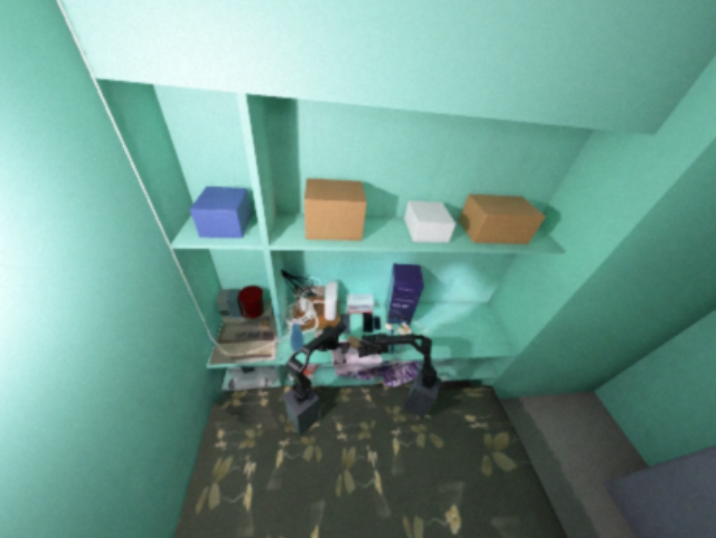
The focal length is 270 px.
Is the dark purple speaker box at x=410, y=280 more than 0.5 meters wide, edge to edge? Write 1 for yes and 0 for no.
0
Depth check: which is nearer the camera, the cardboard carton at x=347, y=198 or the dark purple speaker box at x=410, y=280? Answer in a sentence.
The closer one is the cardboard carton.
will need to grip the cardboard carton at x=347, y=198, how wide is it
Tell me briefly.
0.28 meters
What's the depth to the dark red cylinder at x=246, y=299? Tell me briefly.
Depth: 1.67 meters.
